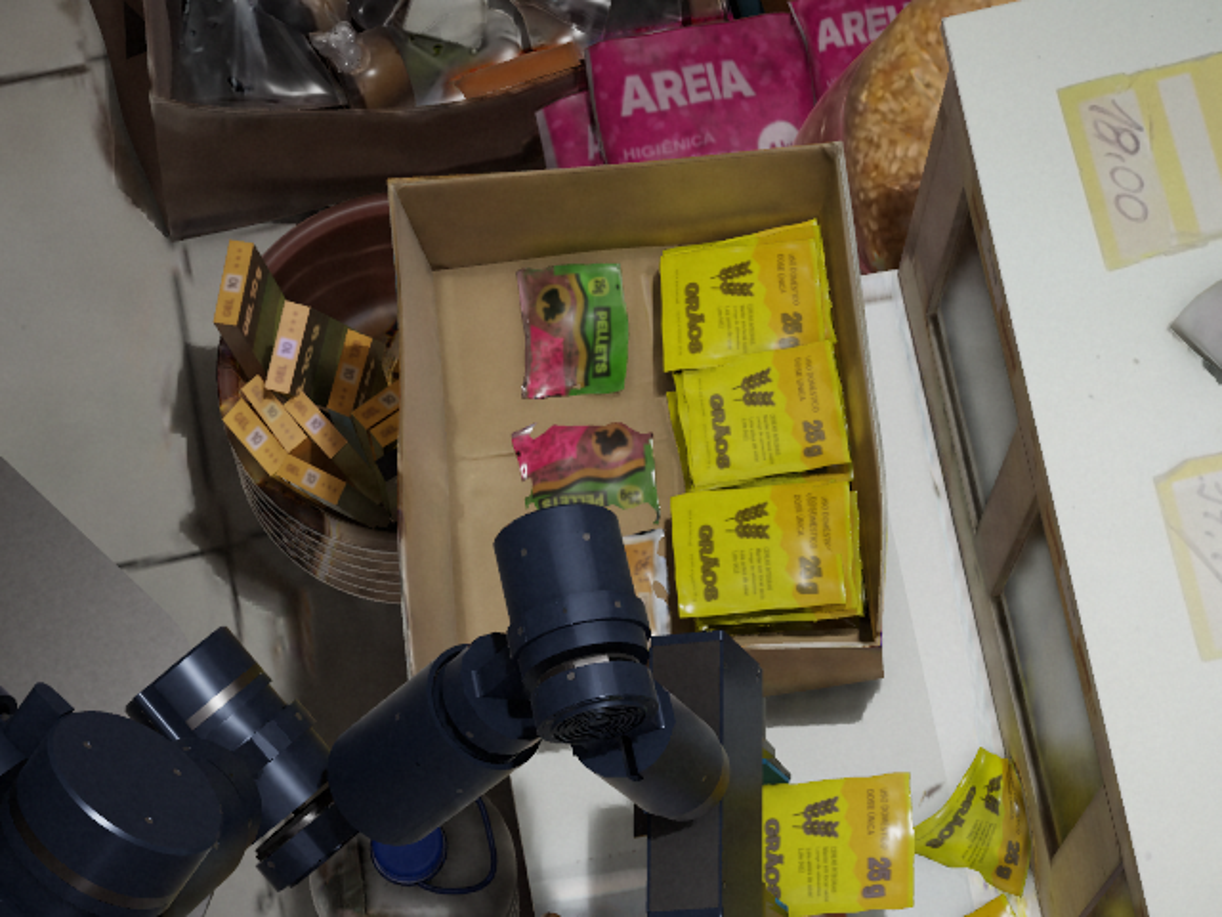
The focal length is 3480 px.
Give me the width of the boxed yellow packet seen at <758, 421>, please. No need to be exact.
Approximately 10 centimetres.
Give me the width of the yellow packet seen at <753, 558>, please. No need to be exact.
Approximately 9 centimetres.
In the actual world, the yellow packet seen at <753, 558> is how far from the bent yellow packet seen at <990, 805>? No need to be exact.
The distance is about 21 centimetres.
